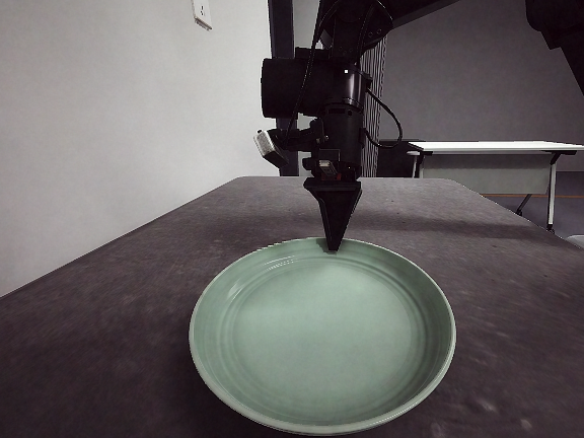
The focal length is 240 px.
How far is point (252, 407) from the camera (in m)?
0.135
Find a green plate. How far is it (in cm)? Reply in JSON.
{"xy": [249, 325], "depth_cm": 19.9}
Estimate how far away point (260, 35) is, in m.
1.124
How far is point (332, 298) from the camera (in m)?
0.226
